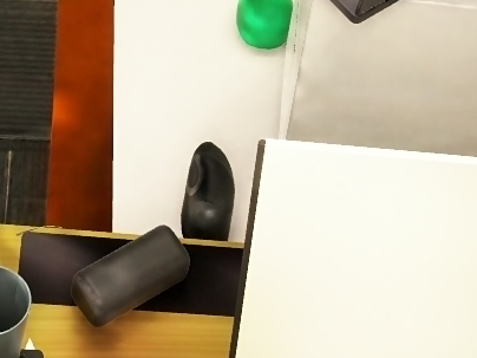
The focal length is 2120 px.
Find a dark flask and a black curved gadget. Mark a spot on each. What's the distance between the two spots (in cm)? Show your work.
Dark flask: at (115, 292), depth: about 230.7 cm
Black curved gadget: at (203, 199), depth: about 251.7 cm
Offset across the image: about 13.8 cm
Depth offset = 251.7 - 230.7 = 21.0 cm
Total distance = sqrt(offset across the image^2 + depth offset^2) = sqrt(13.8^2 + 21.0^2) = 25.1 cm
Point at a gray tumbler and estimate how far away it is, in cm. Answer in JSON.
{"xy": [0, 310], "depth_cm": 229.6}
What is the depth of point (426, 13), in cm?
227.5
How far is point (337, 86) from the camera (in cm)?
239.3
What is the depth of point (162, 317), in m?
2.36
